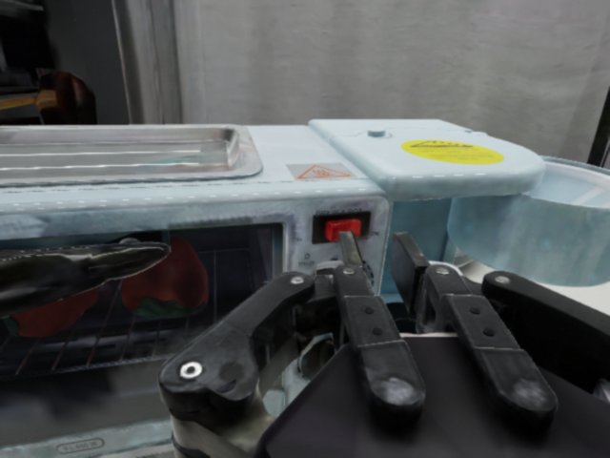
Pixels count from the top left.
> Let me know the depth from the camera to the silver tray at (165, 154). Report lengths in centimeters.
26.1 cm
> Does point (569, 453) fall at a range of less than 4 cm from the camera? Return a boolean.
False
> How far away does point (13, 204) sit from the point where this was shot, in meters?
0.148 m
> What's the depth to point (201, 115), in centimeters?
108.2 cm
